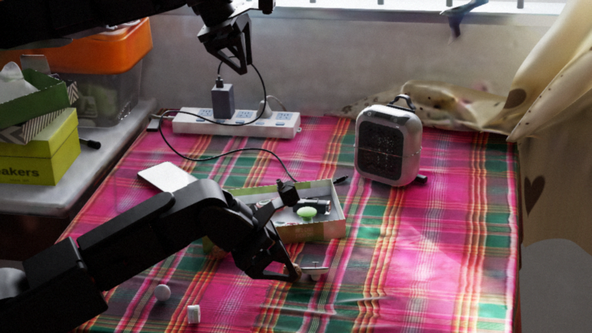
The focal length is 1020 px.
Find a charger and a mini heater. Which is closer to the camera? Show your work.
Charger: pixel (222, 111), depth ≈ 215.6 cm
Mini heater: pixel (382, 126), depth ≈ 188.6 cm
Depths: 188.6 < 215.6
Closer to the camera: mini heater
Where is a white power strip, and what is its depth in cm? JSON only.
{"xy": [290, 123], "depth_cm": 213.4}
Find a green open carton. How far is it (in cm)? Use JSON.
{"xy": [29, 107], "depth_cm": 190.8}
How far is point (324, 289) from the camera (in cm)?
164.3
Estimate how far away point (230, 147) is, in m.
2.11
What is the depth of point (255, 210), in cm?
153.2
